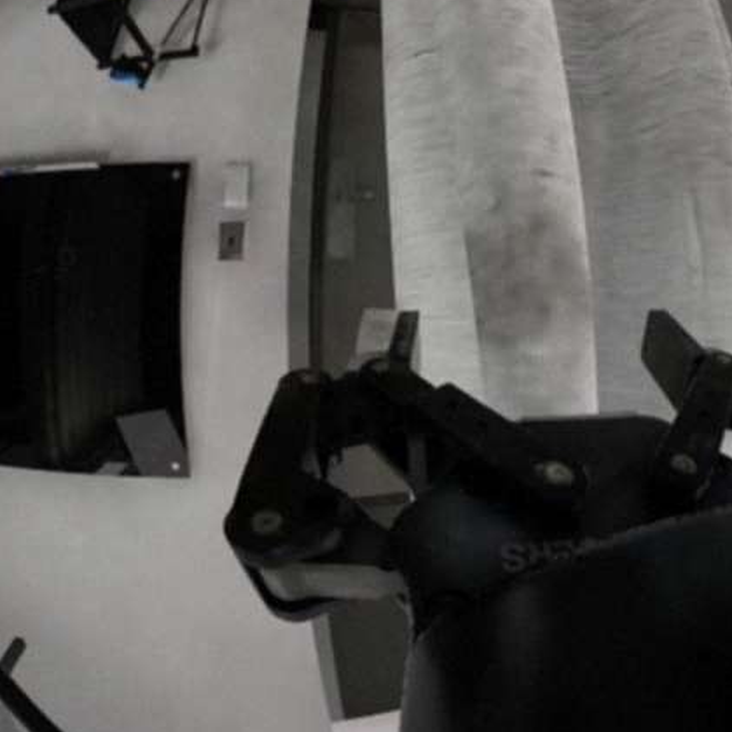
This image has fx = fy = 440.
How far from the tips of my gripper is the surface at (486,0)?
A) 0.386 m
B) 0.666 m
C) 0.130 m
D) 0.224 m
C
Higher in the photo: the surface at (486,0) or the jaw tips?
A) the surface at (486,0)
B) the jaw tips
A
